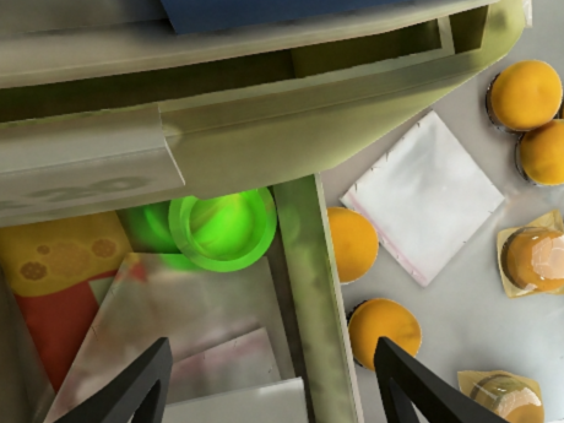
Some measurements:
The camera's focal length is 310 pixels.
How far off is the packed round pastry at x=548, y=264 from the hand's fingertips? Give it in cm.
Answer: about 42.3 centimetres
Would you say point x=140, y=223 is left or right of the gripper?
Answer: left
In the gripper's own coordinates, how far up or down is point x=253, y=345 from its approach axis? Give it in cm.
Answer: down: 7.2 centimetres
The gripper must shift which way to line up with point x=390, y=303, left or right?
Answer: right
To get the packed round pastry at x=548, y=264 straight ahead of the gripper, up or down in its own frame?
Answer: down
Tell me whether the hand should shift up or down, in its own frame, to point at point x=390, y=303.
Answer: down
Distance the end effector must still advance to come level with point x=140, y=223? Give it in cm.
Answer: about 12.3 centimetres
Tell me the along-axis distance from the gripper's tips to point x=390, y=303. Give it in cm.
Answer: about 18.8 centimetres
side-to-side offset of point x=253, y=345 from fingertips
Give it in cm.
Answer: left: 1.1 centimetres
